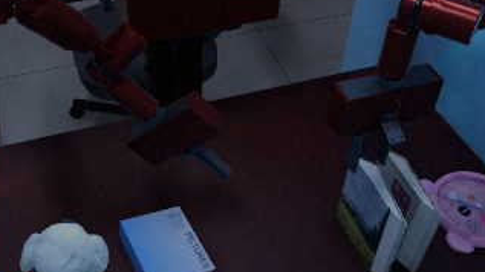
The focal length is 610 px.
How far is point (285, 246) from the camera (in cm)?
115.7
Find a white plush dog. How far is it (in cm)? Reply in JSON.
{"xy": [60, 254], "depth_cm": 91.1}
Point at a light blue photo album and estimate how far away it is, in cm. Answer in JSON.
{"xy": [162, 257], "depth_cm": 108.9}
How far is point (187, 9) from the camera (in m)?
1.149
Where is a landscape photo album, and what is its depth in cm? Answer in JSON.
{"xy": [374, 211], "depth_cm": 105.6}
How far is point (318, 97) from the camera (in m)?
1.474
